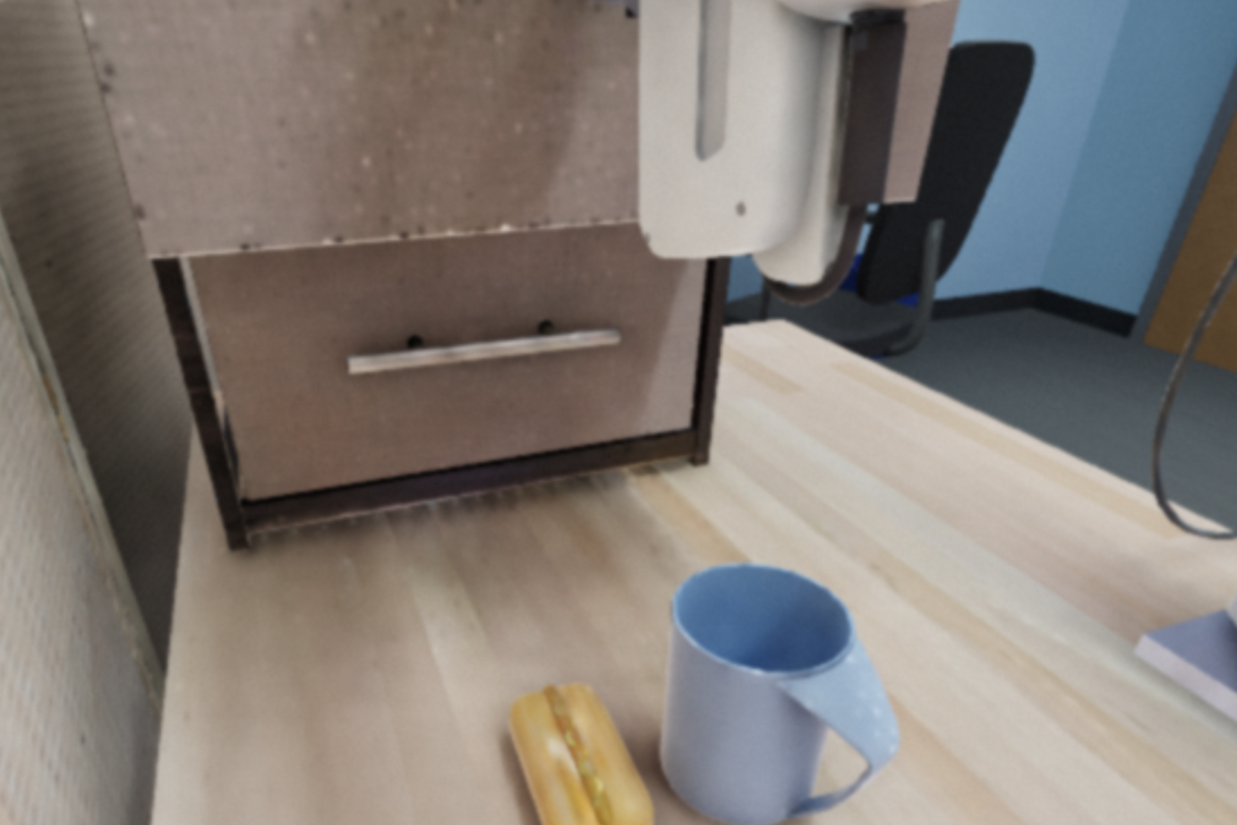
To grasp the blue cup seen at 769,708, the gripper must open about nine centimetres.
